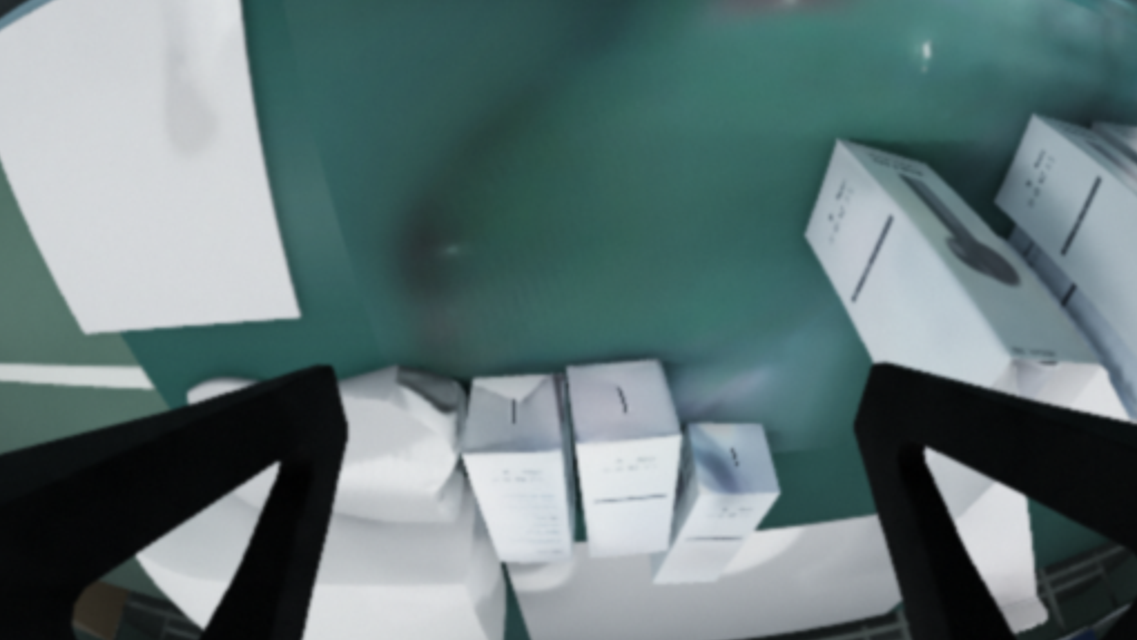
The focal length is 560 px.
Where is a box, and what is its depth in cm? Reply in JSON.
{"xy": [645, 440], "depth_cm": 35.3}
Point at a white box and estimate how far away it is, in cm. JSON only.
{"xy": [1066, 201], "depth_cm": 23.6}
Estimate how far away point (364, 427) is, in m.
0.40
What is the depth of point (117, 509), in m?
0.04
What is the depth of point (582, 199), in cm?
31.8
